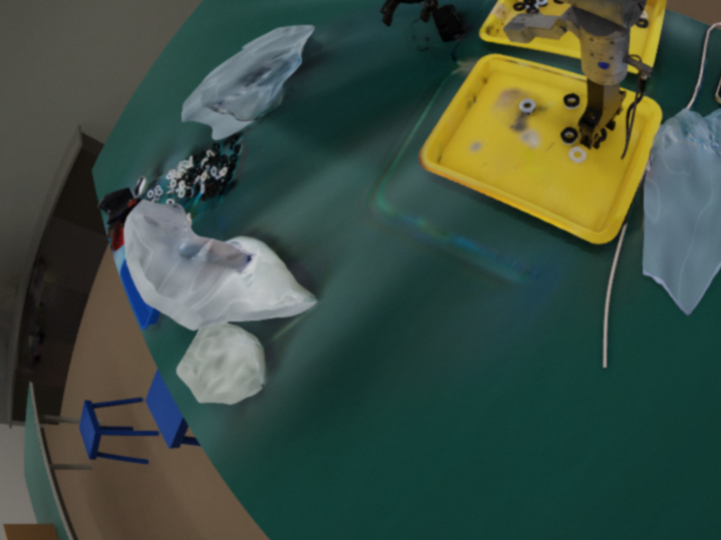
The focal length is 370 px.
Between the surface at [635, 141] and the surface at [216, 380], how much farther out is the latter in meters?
0.224 m
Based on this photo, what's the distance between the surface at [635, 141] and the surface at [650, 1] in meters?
0.361 m
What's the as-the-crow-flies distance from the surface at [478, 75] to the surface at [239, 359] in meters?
0.663 m
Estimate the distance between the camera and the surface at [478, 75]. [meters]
0.557 m
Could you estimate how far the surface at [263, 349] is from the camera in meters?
0.684 m
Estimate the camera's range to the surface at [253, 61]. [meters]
0.808 m
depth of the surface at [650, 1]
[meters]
0.411 m
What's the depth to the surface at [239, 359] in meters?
0.643 m
